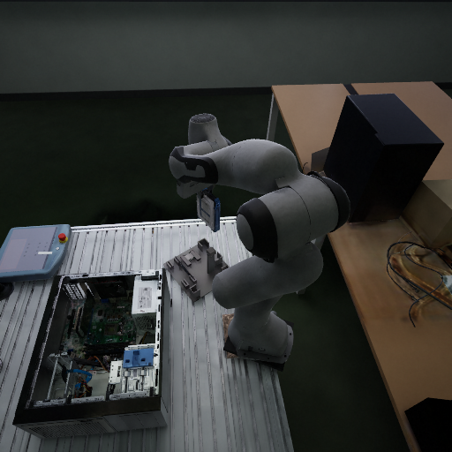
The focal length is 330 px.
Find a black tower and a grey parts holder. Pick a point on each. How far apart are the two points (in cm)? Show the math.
Black tower: at (401, 148), depth ≈ 130.7 cm
Grey parts holder: at (211, 262), depth ≈ 127.6 cm
Gap across the image ≈ 86.7 cm
Depth gap = 130.7 - 127.6 = 3.1 cm
Total distance = sqrt(gap across the image^2 + depth gap^2) = sqrt(86.7^2 + 3.1^2) = 86.8 cm
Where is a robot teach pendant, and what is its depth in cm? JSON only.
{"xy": [20, 251], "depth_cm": 132.5}
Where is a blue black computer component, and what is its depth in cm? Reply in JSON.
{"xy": [209, 201], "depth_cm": 112.1}
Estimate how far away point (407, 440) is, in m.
1.019
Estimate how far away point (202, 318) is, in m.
1.201
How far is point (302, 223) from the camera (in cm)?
56.7
